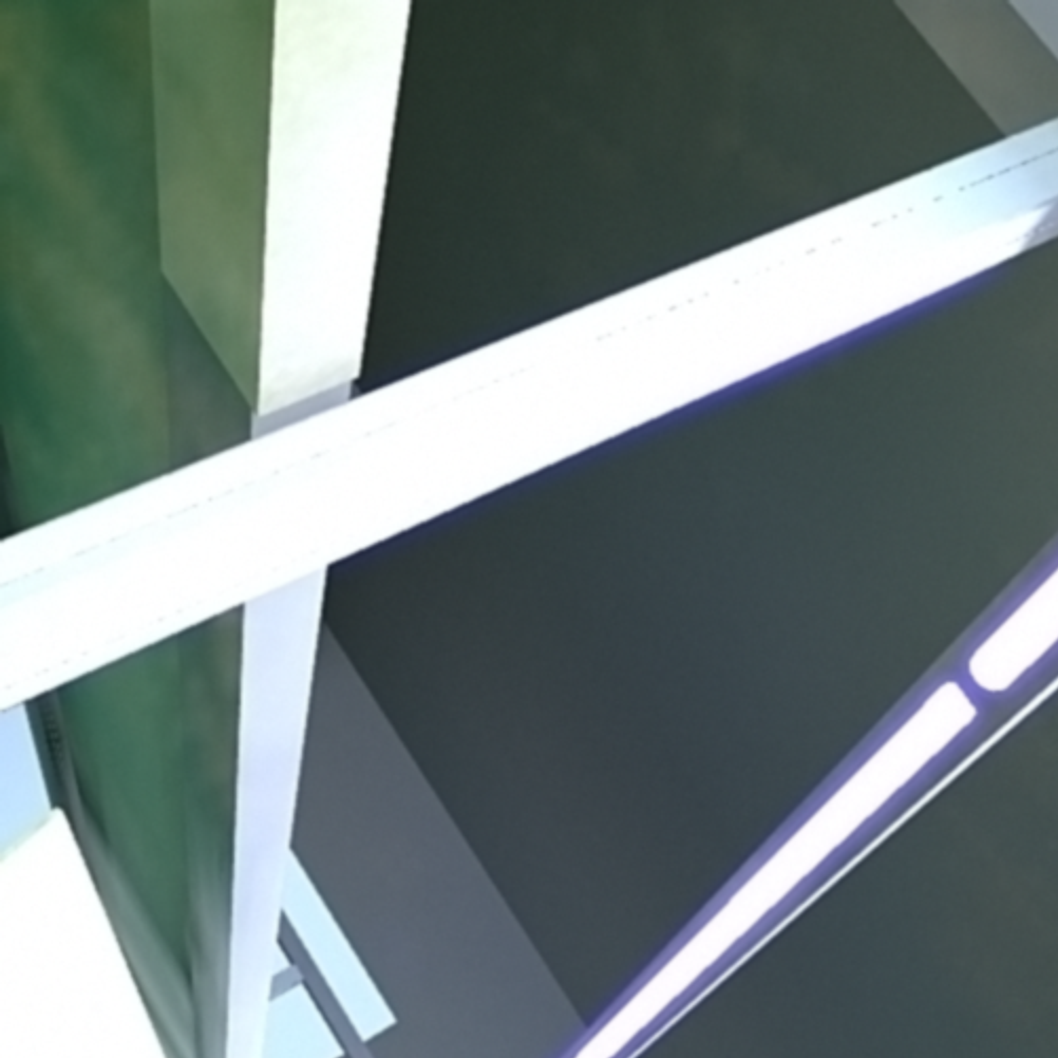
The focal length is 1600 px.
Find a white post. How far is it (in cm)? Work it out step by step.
Pixel: (640, 368)
Edge pixels: (510, 337), (564, 457)
Size in pixels = sqrt((564 - 510)^2 + (457 - 337)^2) = 132 px
Actual size: about 5.5 cm
Depth = focal length * actual size / size in pixels = 1600 * 5.5 / 132 = 66.7 cm
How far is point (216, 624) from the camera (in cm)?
76.9
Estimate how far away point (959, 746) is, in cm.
104.5
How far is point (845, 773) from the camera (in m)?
1.18
